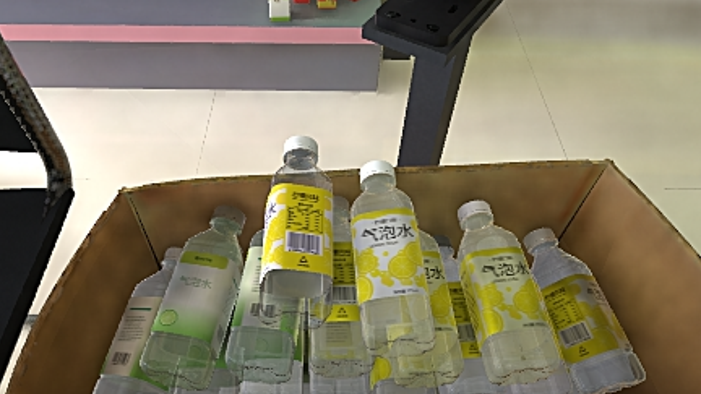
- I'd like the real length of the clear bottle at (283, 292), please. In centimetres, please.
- Approx. 15.7 cm
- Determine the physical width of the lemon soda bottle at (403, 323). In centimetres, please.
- Approx. 5.1 cm
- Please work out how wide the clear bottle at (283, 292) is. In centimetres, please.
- Approx. 5.4 cm
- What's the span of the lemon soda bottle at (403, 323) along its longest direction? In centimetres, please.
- Approx. 16.7 cm
